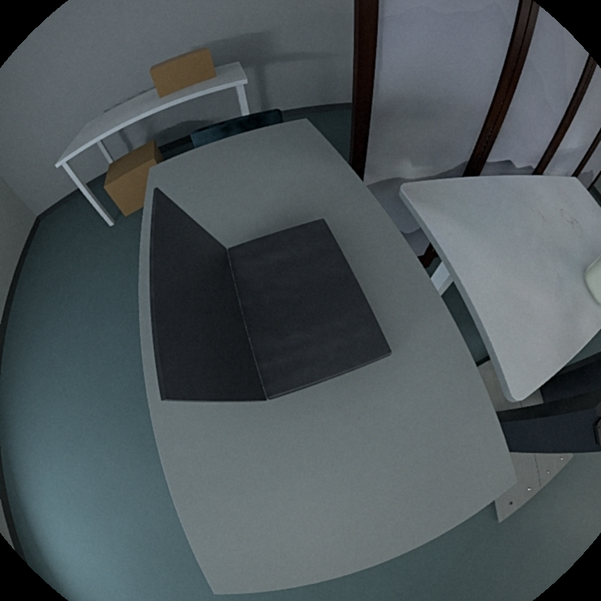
[request] Now determine: the point at 454,401 or the laptop computer at pixel 196,352, which is farther from the camera?
[reply] The point at 454,401.
[request] Which of the point at 368,134 and the point at 351,350 is the camera farther from?
[reply] The point at 368,134.
[request] I need to know: is the point at 478,105 nearer the camera than the point at 548,355 is?
[reply] No.
[request] Say the depth of the point at 409,443. Measure in inches.
[reply] 14.0 inches.
[request] the depth at the point at 236,512? Measure in inches.
[reply] 12.6 inches.
